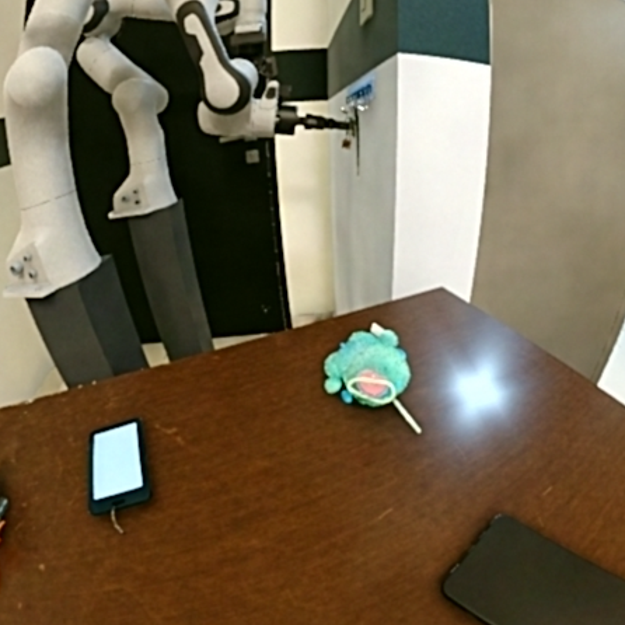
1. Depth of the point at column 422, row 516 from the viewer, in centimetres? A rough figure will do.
23 cm
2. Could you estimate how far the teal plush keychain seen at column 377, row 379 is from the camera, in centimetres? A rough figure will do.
31 cm
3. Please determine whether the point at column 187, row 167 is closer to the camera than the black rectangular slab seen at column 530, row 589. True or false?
False
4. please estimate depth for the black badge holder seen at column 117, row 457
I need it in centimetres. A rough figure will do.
29 cm
